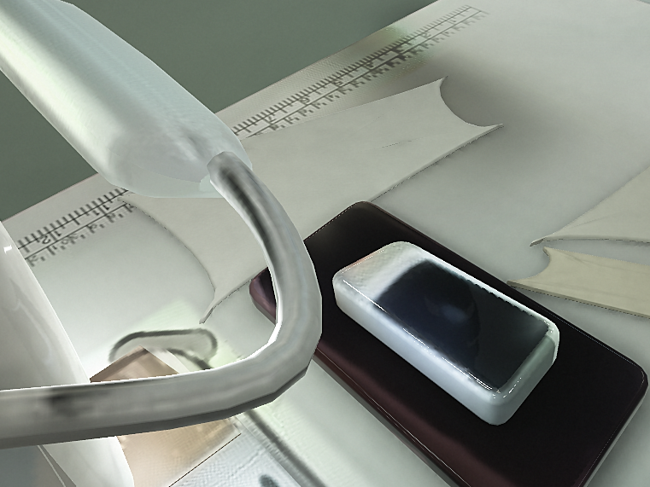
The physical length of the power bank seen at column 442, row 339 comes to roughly 0.081 meters.
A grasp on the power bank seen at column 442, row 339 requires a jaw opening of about 0.039 meters.
